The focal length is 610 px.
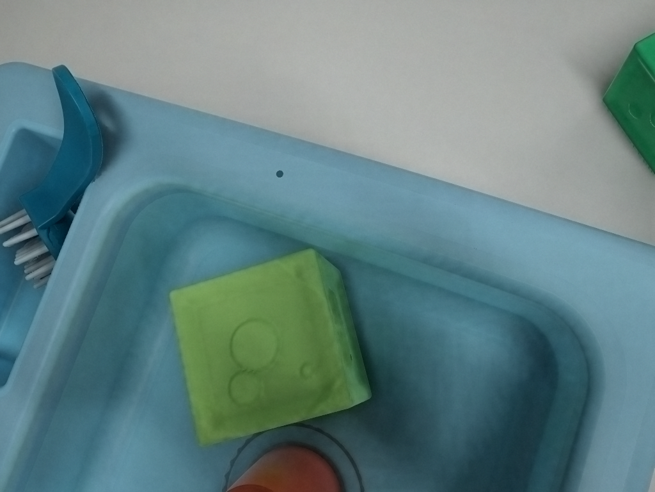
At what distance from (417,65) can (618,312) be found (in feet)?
0.576

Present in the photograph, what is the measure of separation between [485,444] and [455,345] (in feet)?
0.127

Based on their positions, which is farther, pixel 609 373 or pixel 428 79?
pixel 428 79

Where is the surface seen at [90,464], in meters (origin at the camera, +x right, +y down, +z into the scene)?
(-0.099, 0.091, 0.255)

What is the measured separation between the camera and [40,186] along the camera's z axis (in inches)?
8.96

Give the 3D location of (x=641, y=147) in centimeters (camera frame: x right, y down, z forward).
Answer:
(14.1, -4.5, 27.5)

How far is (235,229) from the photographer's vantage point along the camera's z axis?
26.6 centimetres

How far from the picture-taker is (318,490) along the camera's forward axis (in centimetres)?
22.2

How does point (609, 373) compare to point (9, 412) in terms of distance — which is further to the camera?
point (9, 412)

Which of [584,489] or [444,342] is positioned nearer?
[584,489]

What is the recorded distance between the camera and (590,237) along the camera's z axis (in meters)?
0.182

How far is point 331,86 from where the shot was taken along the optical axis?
0.314m

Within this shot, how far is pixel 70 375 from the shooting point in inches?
8.80

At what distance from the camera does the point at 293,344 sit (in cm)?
20.4

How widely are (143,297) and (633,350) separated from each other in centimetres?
18.3

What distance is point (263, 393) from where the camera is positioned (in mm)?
203

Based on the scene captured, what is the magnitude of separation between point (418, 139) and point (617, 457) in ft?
0.574

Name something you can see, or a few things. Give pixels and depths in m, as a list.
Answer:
- blue toy brush (56, 192): 0.225 m
- light green block (263, 334): 0.205 m
